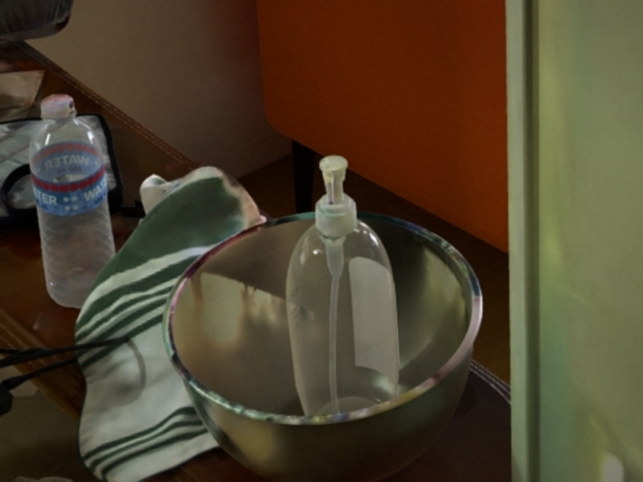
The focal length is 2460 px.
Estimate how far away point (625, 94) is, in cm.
161.3
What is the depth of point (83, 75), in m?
4.067
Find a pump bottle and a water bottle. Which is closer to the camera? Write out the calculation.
Pump bottle: pixel (320, 306), depth ~ 189.7 cm
Water bottle: pixel (68, 162), depth ~ 210.2 cm
Comparison: 189.7 < 210.2
Answer: pump bottle
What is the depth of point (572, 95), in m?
1.657
